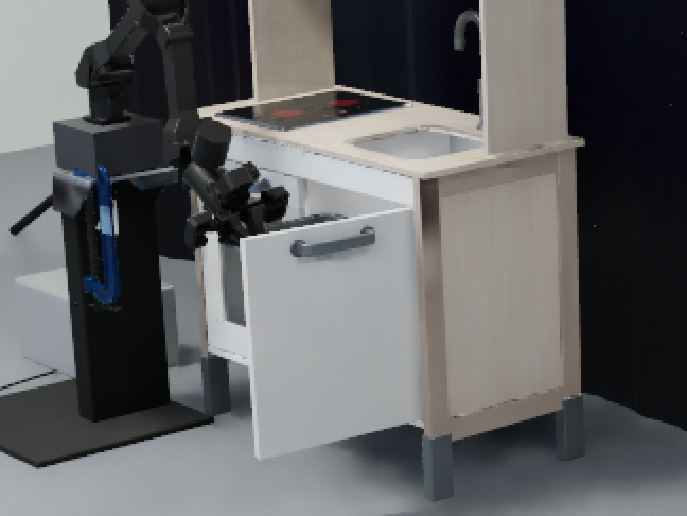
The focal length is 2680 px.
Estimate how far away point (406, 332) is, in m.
4.364
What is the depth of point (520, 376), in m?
4.524
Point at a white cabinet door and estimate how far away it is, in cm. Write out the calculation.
Location: (338, 366)
Edge pixels: (326, 223), (342, 439)
Apparent size = √((342 - 326)² + (439 - 223)²) = 217 px
Real size ≈ 35.7 cm
Depth = focal length · real size / apparent size = 2680 · 35.7 / 217 = 440.9 cm
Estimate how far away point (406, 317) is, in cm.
435.7
